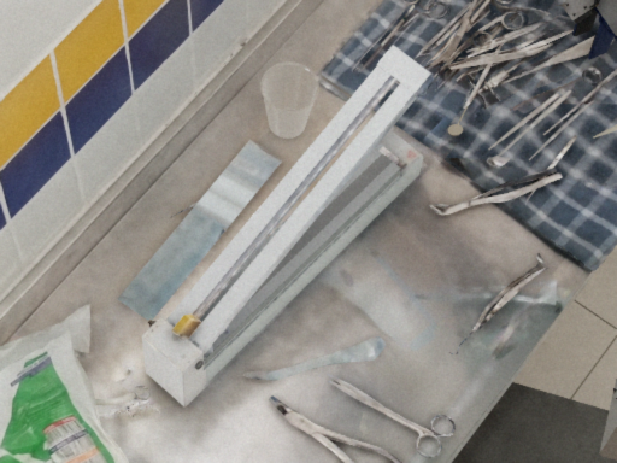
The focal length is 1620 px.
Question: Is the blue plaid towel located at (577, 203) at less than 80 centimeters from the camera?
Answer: Nope.

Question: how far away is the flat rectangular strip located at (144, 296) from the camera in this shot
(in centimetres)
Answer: Approximately 191 centimeters.

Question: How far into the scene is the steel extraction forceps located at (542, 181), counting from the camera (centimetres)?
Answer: Approximately 200 centimeters.

